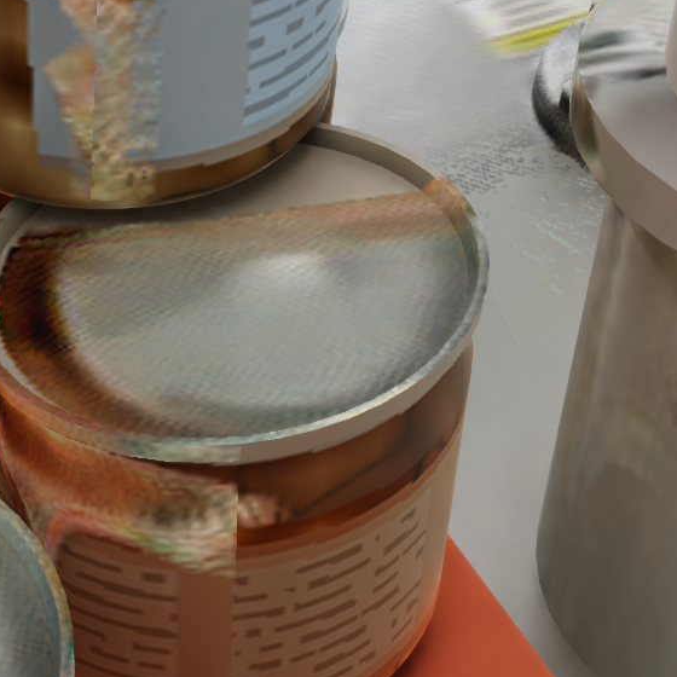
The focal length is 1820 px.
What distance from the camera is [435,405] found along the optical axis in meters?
0.303

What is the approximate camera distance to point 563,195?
0.686 metres

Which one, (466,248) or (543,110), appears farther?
(543,110)

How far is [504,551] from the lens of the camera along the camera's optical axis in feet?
1.837

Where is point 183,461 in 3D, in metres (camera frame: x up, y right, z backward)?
(-0.019, -0.024, -0.279)

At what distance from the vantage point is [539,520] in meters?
0.562

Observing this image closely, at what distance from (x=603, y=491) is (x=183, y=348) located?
22.2 centimetres

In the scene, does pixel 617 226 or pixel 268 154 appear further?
pixel 617 226

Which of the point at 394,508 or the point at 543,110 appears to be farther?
the point at 543,110

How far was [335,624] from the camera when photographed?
31.5 centimetres

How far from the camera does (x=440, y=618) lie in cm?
36.1

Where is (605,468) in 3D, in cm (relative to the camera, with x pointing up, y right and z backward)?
(-3.5, 7.1, -48.7)

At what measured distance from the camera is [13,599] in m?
0.258

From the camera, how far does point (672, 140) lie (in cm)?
41.1

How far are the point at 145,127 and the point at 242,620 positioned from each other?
0.276 ft

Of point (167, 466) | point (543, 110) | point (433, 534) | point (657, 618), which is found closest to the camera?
point (167, 466)

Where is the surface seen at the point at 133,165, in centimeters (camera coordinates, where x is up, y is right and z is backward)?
(2.9, -3.5, -30.7)

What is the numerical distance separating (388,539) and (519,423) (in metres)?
0.294

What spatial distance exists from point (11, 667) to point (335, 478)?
0.065m

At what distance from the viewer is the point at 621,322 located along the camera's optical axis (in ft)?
1.511

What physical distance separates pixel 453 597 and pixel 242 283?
0.305ft

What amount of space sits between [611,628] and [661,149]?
0.530 ft

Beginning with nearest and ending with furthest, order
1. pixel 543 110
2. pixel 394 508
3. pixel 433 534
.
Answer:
1. pixel 394 508
2. pixel 433 534
3. pixel 543 110
